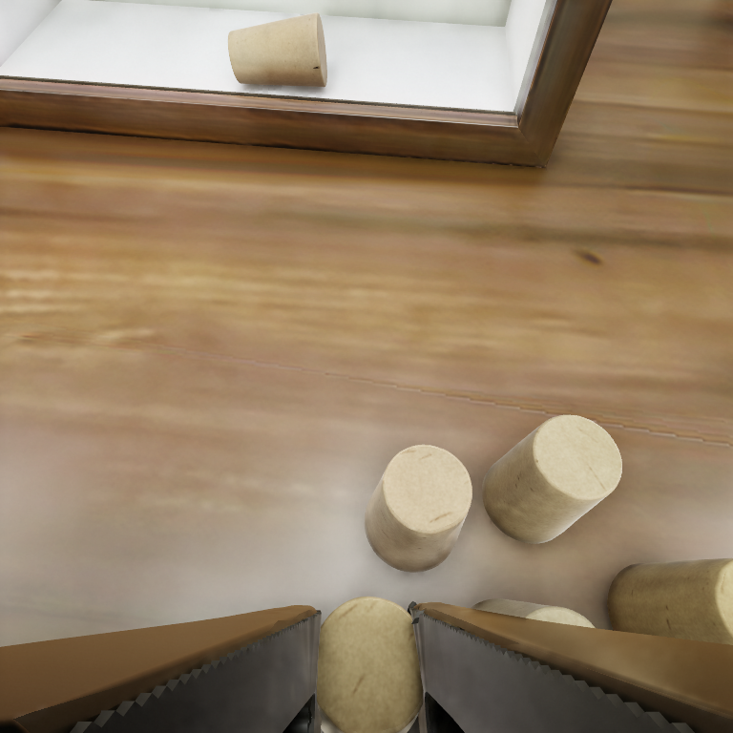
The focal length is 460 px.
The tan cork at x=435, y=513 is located 0.9 inches from the end effector's fingertips.
